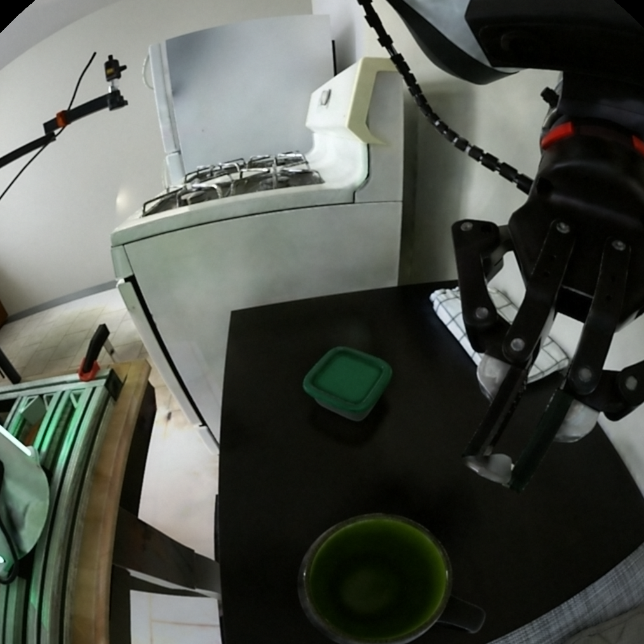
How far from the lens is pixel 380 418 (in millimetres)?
353

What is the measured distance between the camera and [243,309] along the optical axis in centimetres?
56.1

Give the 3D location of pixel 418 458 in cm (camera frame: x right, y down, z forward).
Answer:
(10.5, 14.7, 30.5)

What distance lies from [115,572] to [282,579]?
0.264 meters

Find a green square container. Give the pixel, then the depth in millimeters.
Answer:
(338,374), 367 millimeters

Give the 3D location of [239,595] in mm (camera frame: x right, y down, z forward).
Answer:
(-76, 245, 196)

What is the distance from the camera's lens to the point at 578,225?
0.100 meters

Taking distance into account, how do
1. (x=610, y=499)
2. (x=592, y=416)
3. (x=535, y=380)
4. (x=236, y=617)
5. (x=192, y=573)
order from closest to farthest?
1. (x=592, y=416)
2. (x=236, y=617)
3. (x=610, y=499)
4. (x=535, y=380)
5. (x=192, y=573)

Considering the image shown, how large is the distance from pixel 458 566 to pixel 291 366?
328 millimetres

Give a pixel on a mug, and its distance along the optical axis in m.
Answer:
(367, 582), 0.200 m

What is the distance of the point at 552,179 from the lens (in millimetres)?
105

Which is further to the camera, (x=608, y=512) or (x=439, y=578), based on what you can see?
(x=608, y=512)

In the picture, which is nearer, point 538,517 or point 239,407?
point 538,517

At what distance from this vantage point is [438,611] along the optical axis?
109 mm

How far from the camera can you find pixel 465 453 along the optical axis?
91 millimetres

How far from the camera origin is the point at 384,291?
57.5 centimetres

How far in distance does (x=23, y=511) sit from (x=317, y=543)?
1.075 ft

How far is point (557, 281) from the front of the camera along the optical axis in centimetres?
9.1

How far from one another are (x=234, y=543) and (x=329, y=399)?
18.6 cm
